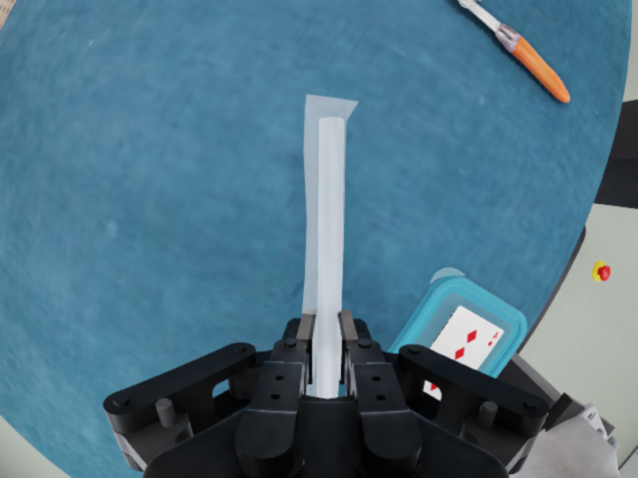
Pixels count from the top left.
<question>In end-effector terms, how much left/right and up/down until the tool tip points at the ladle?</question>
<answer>right by 147mm, up by 204mm</answer>
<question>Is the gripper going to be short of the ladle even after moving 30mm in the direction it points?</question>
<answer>yes</answer>
